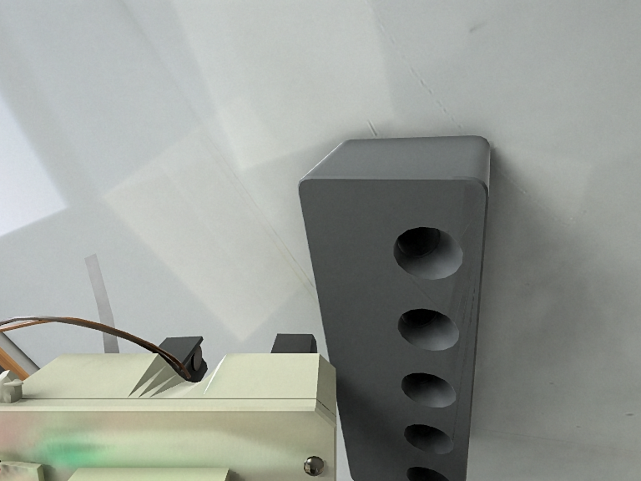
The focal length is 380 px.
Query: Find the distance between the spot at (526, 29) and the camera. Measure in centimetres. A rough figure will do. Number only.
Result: 9
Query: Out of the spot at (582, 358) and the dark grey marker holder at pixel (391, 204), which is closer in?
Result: dark grey marker holder at pixel (391, 204)
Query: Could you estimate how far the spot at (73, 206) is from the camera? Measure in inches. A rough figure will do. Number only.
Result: 8
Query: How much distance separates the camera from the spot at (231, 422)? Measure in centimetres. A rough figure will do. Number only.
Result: 8
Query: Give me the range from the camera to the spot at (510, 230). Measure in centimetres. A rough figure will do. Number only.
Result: 12
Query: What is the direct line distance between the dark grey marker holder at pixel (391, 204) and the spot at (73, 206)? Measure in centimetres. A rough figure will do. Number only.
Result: 18
